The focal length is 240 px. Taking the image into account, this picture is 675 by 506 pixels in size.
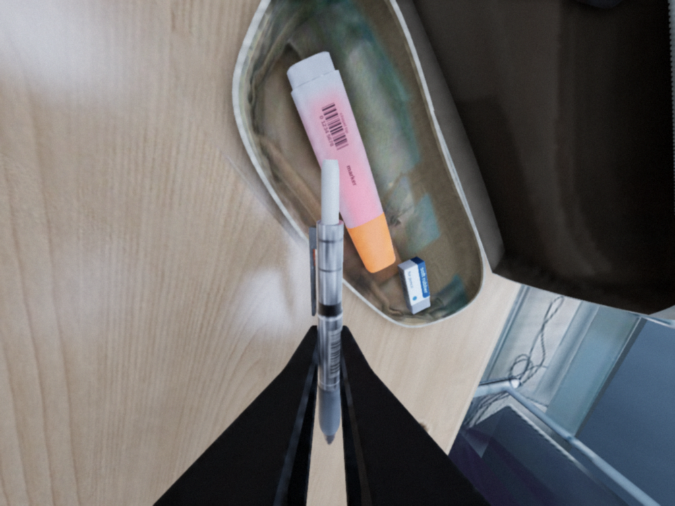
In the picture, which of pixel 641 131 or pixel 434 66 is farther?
pixel 434 66

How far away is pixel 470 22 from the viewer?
0.107m

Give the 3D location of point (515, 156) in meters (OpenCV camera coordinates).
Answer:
(0.101, -0.055, 0.134)

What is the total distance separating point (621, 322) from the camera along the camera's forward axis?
3.802ft

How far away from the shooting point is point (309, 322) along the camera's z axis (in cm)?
17.7

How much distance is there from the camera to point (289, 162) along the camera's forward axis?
0.132m

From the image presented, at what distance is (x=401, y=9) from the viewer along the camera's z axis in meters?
0.110

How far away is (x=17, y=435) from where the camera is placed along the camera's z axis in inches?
5.15

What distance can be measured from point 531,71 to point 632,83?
0.034 m

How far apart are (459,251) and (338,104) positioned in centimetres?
14.4

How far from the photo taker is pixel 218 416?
0.173 m

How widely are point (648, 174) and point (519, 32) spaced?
0.087 meters

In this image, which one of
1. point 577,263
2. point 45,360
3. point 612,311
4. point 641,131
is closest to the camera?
point 641,131

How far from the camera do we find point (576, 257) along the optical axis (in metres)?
0.147

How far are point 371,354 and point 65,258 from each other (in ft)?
0.679

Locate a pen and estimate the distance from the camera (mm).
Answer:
[329,345], 96 mm

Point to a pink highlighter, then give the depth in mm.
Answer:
[321,105], 113 mm

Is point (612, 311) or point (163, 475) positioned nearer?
point (163, 475)

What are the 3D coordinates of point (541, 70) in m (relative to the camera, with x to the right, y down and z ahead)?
(0.086, -0.077, 0.100)
